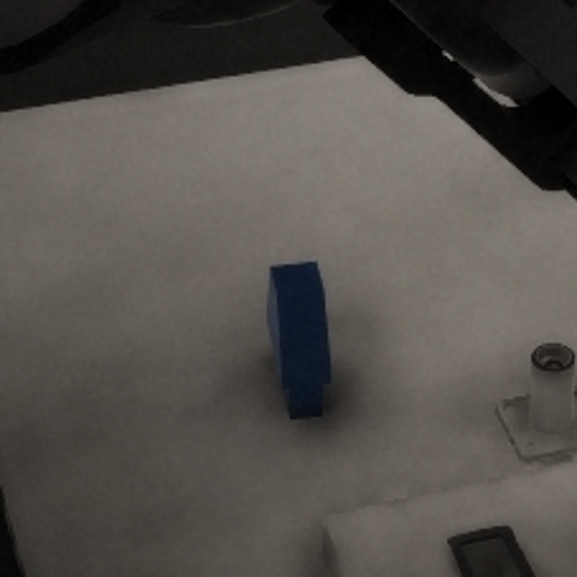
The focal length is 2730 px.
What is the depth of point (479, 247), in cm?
57.0
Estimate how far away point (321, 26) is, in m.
0.656
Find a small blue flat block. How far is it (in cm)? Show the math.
Location: (288, 316)
Opposite edges: (292, 264), (305, 416)
Apparent size = sqrt((305 - 292)^2 + (416 - 264)^2) = 153 px
True size ≈ 2.9 cm
Distance from the camera = focal length * true size / apparent size = 2730 * 2.9 / 153 = 51.7 cm
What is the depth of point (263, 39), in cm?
65.0
